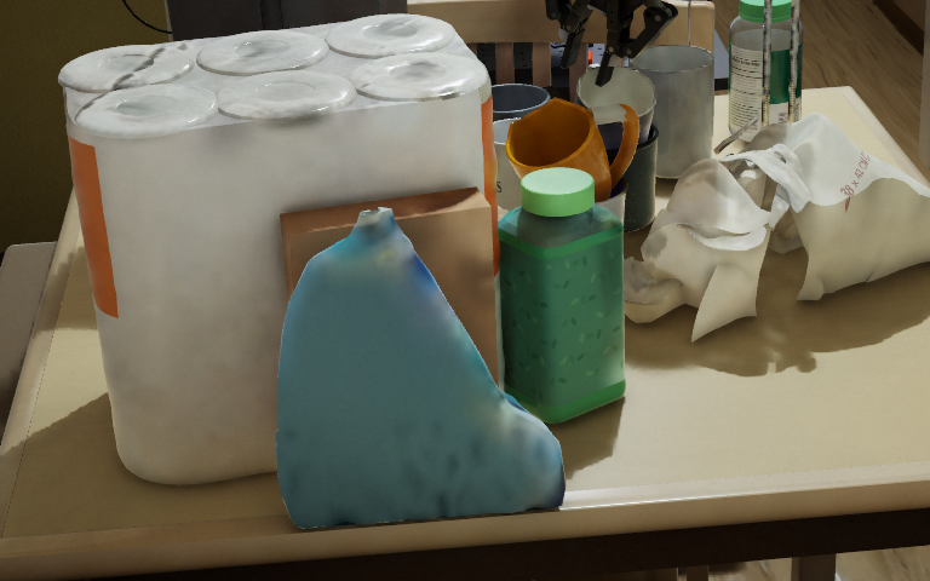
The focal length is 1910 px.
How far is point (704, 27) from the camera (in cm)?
223.8
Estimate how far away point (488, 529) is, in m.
1.434
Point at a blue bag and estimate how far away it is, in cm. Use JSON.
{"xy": [374, 316], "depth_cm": 134.6}
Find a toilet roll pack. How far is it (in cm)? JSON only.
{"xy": [258, 120], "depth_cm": 137.7}
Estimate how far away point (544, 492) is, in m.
1.422
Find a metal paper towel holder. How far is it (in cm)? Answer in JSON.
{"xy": [765, 36], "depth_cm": 194.3}
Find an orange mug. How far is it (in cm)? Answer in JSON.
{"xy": [561, 134], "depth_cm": 178.9}
